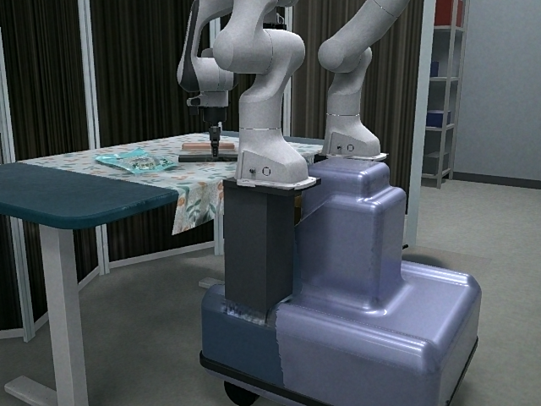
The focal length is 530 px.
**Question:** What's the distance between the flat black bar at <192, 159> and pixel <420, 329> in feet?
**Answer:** ~2.8 feet.

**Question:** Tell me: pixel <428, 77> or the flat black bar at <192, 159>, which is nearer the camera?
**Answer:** The flat black bar at <192, 159>.

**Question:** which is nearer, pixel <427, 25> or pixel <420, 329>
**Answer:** Pixel <420, 329>.

